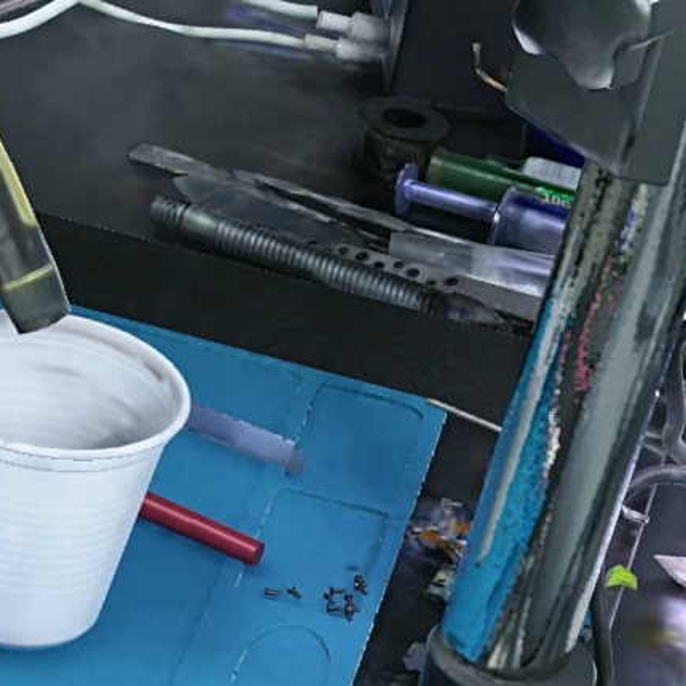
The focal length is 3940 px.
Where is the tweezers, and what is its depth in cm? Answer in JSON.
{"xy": [262, 441], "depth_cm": 107.9}
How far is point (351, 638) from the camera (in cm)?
101.2
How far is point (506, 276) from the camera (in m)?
1.221
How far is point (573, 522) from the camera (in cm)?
94.5
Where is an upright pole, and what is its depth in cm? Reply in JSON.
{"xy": [524, 527], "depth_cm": 94.7}
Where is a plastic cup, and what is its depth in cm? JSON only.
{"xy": [24, 496], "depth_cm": 94.0}
